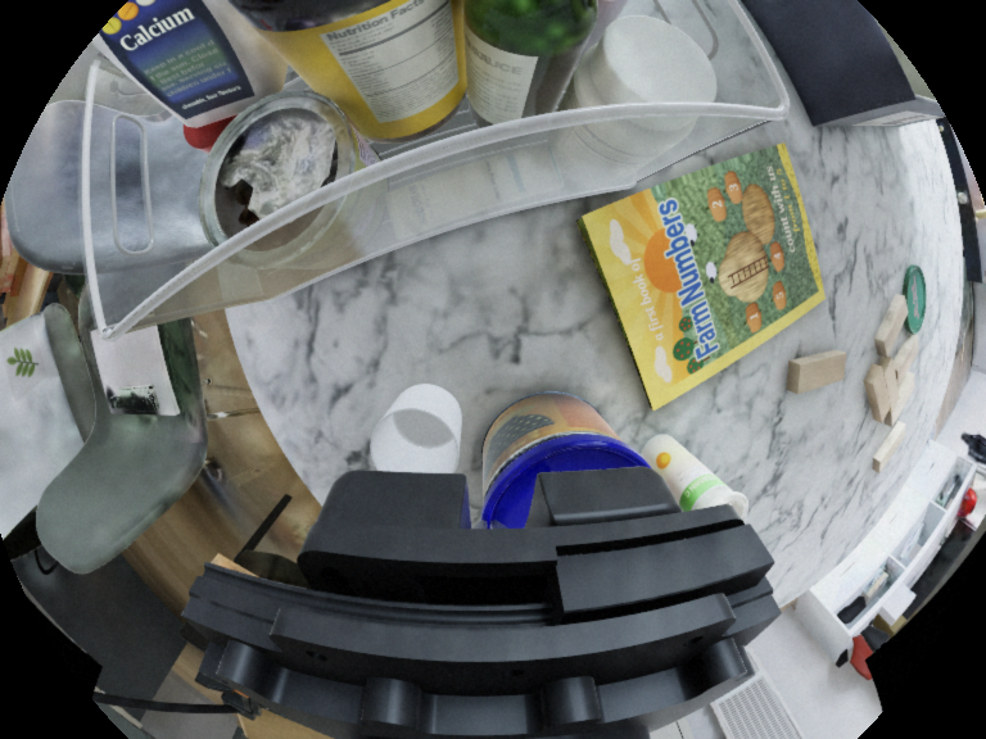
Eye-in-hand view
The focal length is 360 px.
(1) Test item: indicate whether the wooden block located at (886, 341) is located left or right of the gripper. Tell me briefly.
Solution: Pretty sure it's right.
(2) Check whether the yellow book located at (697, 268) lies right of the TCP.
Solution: Yes
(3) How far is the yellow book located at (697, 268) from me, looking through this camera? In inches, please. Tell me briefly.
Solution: Roughly 7.4in from the viewpoint.
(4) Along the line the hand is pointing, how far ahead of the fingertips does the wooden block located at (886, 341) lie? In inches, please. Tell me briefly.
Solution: Around 3.1in forward.
